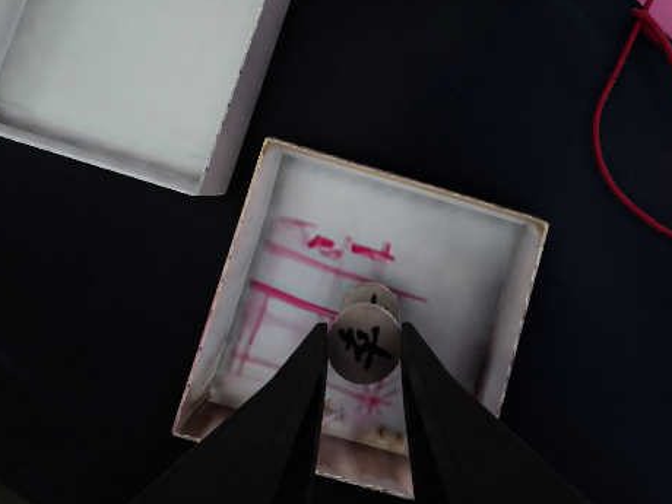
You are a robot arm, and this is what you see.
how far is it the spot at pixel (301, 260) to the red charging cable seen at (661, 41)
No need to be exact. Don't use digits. nineteen centimetres
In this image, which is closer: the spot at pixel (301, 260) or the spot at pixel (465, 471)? the spot at pixel (465, 471)
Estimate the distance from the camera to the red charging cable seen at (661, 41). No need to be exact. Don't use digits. eleven centimetres
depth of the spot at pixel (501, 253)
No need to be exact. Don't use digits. thirteen centimetres
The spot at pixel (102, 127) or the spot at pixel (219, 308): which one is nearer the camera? the spot at pixel (219, 308)
